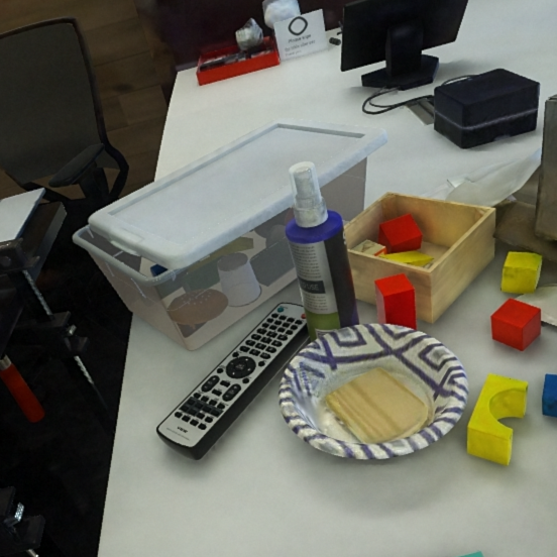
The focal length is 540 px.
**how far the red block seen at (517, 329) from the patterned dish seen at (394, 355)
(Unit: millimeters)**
Approx. 105mm.

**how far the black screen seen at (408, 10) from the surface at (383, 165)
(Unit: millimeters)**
Approx. 447mm.

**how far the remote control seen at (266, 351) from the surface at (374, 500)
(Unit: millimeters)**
Approx. 178mm.

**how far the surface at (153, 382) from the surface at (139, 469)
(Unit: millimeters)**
Approx. 110mm.

